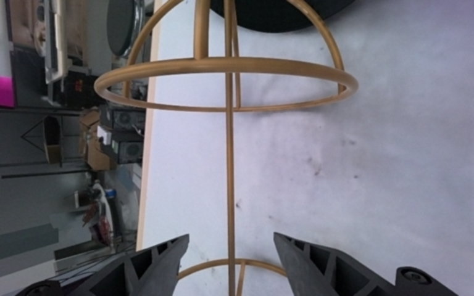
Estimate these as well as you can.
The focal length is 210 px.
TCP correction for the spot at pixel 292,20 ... Right: 5.8 cm, up: 16.2 cm
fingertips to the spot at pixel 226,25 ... Left: 0.4 cm, up: 13.1 cm, forward: 4.4 cm
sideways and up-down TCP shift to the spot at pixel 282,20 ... Right: 5.0 cm, up: 16.7 cm
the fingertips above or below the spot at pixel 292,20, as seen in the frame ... Below
